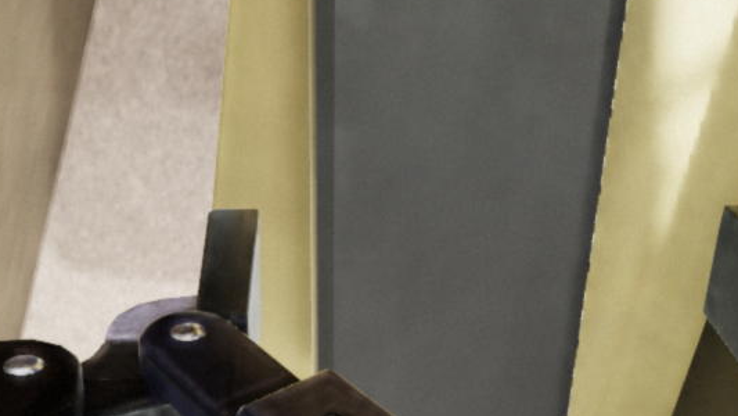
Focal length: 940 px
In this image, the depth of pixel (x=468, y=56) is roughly 0.192m.
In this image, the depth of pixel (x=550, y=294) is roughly 0.218m.
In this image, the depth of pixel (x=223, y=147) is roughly 0.234m.
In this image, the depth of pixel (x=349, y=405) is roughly 0.095m.
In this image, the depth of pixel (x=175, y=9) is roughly 0.945m.
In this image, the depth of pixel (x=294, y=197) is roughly 0.241m.
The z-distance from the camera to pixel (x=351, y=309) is 0.217m.
